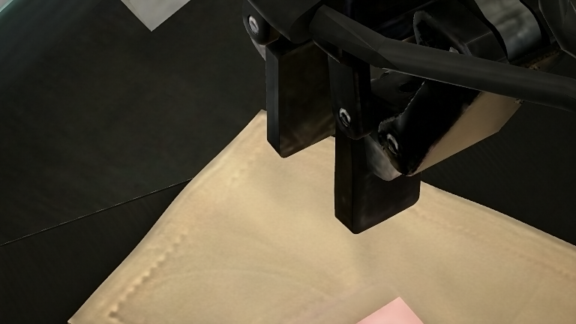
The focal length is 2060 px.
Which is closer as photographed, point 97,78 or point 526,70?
point 526,70

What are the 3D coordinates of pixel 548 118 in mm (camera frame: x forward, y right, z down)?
(666, 84, -14)

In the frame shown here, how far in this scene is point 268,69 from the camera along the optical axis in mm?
521

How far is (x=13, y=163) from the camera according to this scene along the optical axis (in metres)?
2.000

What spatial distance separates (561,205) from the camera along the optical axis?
0.639 meters

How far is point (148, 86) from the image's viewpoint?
2.075m

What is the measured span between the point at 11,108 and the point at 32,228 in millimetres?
163

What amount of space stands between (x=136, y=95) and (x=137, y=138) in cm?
6.0

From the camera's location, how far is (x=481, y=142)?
0.659 metres

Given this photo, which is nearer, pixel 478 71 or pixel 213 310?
pixel 478 71

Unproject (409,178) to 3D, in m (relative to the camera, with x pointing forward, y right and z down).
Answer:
(0.518, 0.031, 0.004)

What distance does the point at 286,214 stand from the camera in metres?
0.634

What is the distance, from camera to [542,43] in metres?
0.433

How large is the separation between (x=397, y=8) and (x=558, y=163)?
193mm

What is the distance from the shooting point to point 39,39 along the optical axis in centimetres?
208.3

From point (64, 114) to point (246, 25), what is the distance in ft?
5.079

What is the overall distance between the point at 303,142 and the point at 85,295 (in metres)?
0.110

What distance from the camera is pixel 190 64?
2098mm

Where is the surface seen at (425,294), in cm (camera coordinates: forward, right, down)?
(61.2, 4.1, 3.9)

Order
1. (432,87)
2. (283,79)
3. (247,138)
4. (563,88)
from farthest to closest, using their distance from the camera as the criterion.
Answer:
(247,138) > (283,79) > (432,87) > (563,88)

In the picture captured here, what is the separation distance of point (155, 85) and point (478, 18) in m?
1.654

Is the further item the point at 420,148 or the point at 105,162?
the point at 105,162

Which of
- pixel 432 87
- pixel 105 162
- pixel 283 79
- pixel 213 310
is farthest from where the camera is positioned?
pixel 105 162
